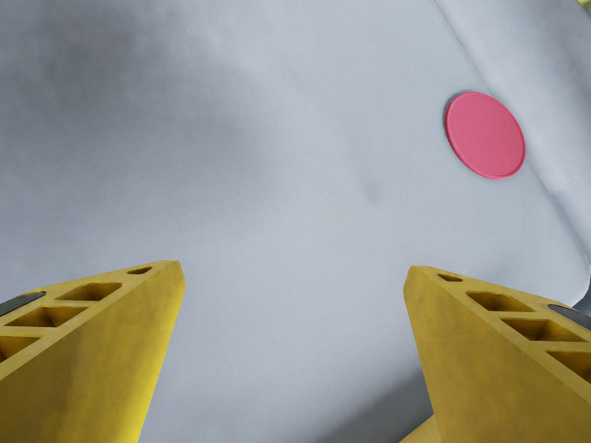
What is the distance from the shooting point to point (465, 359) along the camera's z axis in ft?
0.215

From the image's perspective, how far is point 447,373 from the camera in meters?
0.073

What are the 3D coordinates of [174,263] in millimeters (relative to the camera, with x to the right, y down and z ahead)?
(-41, 14, 92)

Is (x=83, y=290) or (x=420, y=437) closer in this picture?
(x=83, y=290)

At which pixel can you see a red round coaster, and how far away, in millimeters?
(476,118), 258 millimeters

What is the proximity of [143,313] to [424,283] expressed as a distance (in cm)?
8.3

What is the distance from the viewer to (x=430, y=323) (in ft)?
0.266

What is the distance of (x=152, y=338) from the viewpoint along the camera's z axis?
8.0 centimetres

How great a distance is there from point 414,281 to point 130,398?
89 mm

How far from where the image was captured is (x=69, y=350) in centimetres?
5.2

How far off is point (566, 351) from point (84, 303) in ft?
0.323

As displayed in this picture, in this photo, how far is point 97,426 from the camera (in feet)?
0.198

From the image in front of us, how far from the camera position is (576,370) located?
0.053 m

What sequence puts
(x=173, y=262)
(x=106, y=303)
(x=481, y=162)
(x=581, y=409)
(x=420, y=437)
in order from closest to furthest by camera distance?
(x=581, y=409)
(x=106, y=303)
(x=173, y=262)
(x=420, y=437)
(x=481, y=162)

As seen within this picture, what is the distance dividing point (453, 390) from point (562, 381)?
0.110 ft

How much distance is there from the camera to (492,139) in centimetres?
25.6

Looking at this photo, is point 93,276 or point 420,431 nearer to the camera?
point 93,276

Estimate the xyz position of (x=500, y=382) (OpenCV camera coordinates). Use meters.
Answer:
(0.041, 0.032, 0.055)
